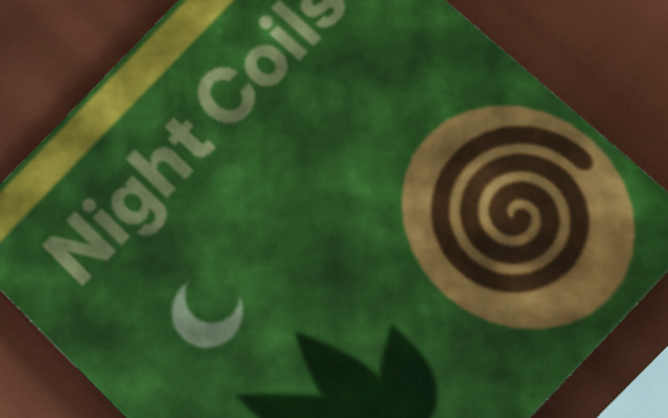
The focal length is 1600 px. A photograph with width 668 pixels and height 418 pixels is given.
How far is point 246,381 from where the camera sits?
1.346 feet

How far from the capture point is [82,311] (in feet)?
1.360

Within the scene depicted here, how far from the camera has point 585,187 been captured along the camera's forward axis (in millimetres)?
414

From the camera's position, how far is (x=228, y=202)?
41.7cm

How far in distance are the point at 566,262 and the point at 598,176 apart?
2.3cm

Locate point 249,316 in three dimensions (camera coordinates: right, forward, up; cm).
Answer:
(-2.2, 41.3, -2.8)

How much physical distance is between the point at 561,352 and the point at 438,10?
9.3 cm

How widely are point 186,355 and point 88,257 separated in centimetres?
3.6

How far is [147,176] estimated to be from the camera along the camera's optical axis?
419mm

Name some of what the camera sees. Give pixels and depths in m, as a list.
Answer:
- green box [272,264]: 0.414 m

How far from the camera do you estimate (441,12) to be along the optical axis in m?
0.423

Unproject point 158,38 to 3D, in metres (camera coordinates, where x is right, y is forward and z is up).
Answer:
(-0.047, 0.425, 0.046)

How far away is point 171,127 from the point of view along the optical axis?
0.421 m

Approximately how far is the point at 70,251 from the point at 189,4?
0.241ft

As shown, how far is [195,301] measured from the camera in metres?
0.414
